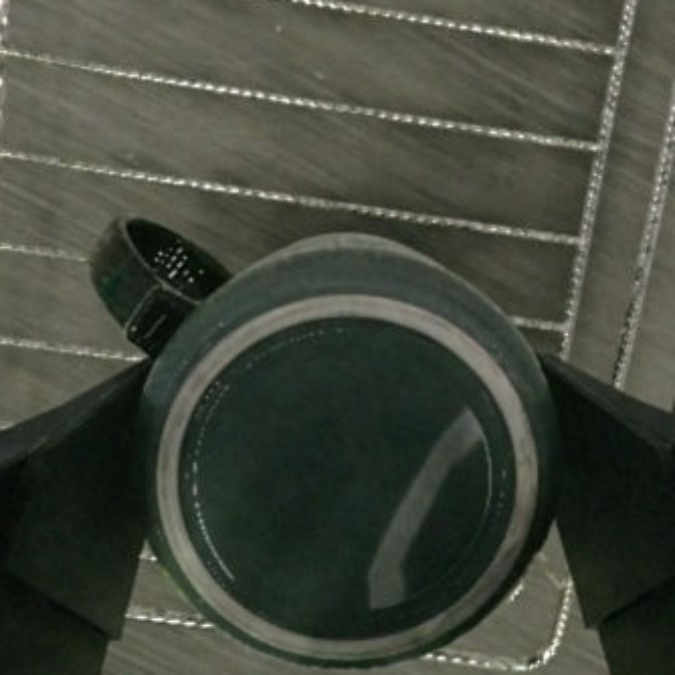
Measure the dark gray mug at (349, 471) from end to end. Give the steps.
Real size ≈ 8.3 cm
Opposite edges: (301, 240), (390, 666)
Apparent size = √((390 − 301)² + (666 − 240)²) = 435 px
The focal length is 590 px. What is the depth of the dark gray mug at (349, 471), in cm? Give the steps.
Distance = focal length × real size / apparent size = 590 × 8.3 / 435 = 11.3 cm
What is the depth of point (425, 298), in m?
0.11
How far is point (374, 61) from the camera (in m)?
0.21
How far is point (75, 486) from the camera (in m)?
0.10
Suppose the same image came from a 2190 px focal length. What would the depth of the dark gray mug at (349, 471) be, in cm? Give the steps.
Distance = focal length × real size / apparent size = 2190 × 8.3 / 435 = 41.8 cm
